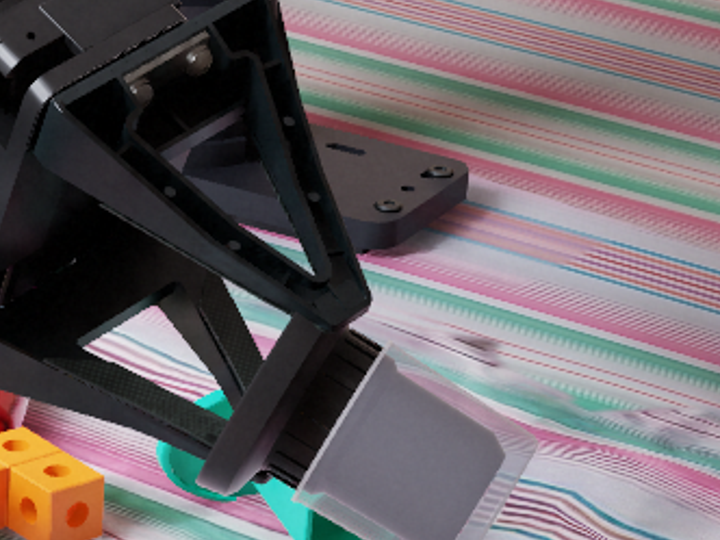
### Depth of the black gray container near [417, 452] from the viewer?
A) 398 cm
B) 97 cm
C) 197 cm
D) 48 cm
B

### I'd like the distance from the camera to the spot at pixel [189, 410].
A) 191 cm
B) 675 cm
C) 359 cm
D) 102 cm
D

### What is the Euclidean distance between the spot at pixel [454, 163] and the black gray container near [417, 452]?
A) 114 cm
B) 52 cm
B

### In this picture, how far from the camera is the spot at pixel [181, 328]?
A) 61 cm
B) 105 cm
B

